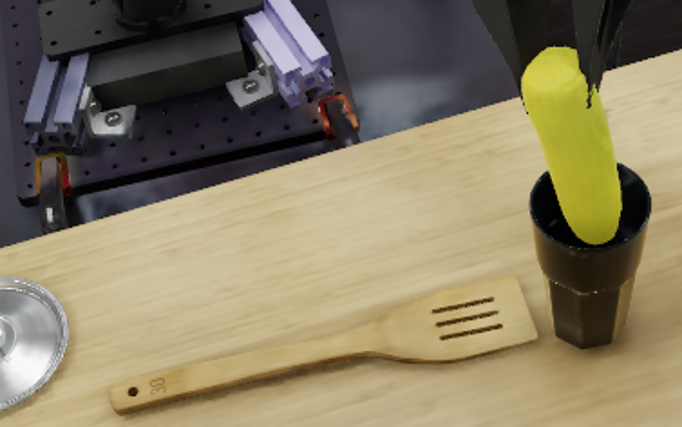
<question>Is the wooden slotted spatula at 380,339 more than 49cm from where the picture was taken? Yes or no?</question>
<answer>yes</answer>
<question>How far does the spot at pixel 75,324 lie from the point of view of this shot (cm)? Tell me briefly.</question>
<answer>It's 110.3cm away.</answer>
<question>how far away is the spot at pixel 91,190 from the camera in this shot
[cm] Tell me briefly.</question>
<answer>I'd estimate 130.5cm.</answer>
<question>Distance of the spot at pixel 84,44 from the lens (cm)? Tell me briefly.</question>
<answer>Around 132.7cm.</answer>
